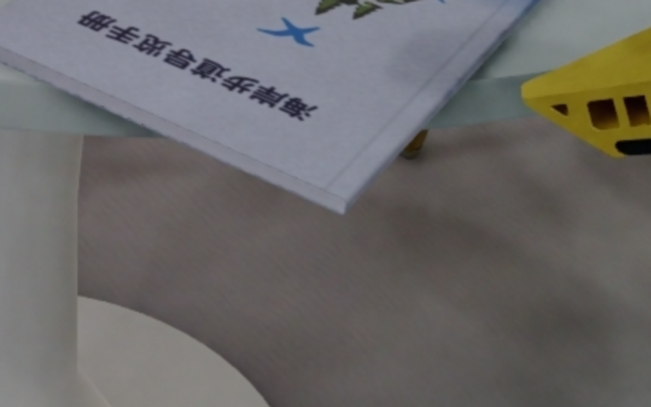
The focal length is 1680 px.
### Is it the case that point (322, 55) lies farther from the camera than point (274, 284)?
no

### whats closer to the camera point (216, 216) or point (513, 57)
point (513, 57)

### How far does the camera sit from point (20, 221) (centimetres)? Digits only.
118.5

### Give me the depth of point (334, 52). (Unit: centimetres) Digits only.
59.3

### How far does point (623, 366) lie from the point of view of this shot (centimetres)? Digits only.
163.2

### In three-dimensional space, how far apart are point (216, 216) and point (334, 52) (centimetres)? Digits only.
113.7

